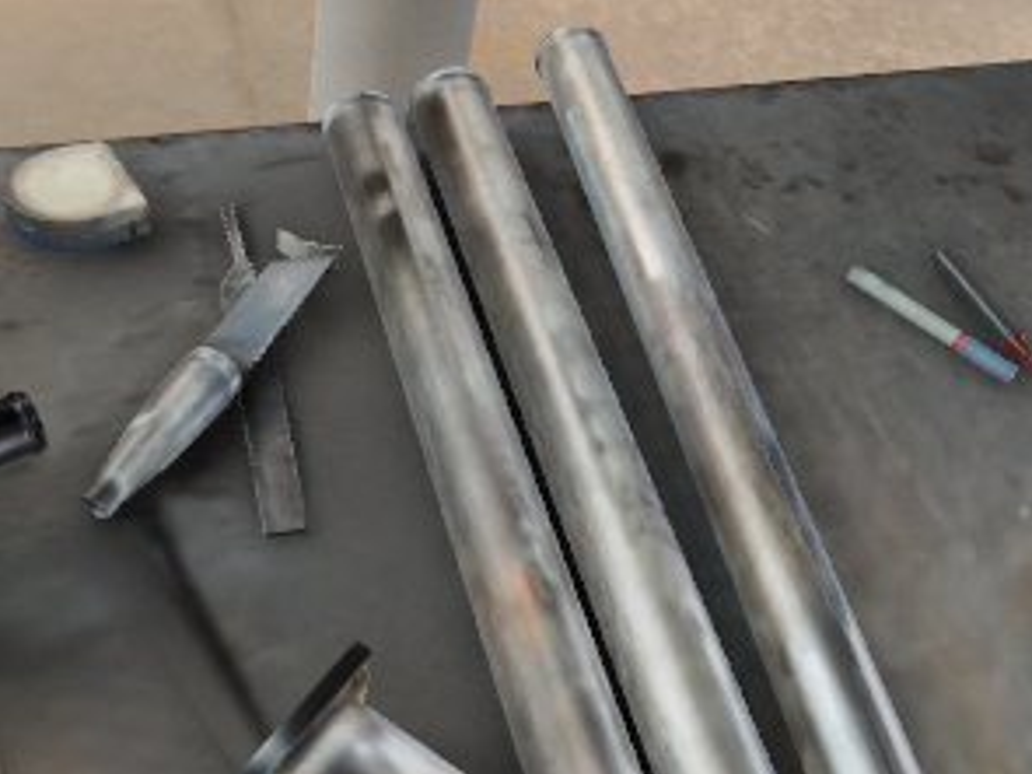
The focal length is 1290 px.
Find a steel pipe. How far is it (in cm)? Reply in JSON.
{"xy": [655, 646], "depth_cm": 64.2}
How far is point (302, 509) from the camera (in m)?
0.698
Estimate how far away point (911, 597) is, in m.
0.762
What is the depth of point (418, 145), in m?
0.915
